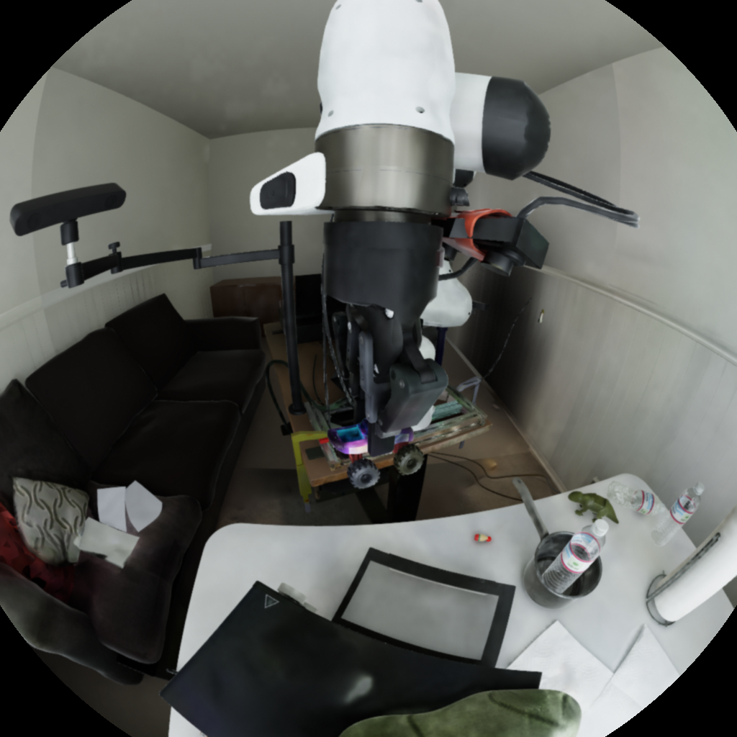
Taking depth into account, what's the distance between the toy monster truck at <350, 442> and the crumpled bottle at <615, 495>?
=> 779 mm.
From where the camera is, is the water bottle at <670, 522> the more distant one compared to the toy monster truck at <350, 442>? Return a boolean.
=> True
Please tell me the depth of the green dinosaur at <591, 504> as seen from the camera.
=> 534 mm.
